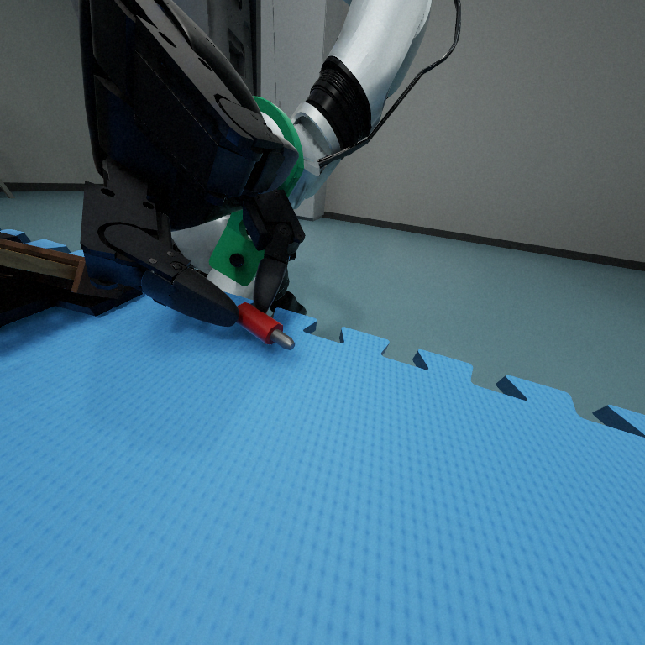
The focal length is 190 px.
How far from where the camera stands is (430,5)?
0.523 ft

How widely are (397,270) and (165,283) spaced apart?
1384mm

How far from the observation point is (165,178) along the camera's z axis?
0.299 feet

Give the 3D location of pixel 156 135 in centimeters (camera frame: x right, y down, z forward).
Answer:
(-5.7, -6.4, 6.4)

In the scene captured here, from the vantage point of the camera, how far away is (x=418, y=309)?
890mm

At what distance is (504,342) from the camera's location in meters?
0.751

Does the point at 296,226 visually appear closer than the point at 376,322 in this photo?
Yes

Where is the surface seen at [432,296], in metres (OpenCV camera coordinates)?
(0.596, -0.144, 1.020)

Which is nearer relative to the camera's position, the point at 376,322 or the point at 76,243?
the point at 376,322

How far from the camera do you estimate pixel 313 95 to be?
6.82 inches

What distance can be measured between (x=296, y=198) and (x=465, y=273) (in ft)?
5.341

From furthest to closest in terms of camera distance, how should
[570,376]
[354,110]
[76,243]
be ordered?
[76,243] → [570,376] → [354,110]

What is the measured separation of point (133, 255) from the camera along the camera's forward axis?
75 millimetres

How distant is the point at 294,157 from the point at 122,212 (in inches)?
3.22

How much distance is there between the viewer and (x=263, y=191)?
0.093 m

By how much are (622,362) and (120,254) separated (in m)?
1.412

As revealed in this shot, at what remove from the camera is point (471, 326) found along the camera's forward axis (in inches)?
32.29
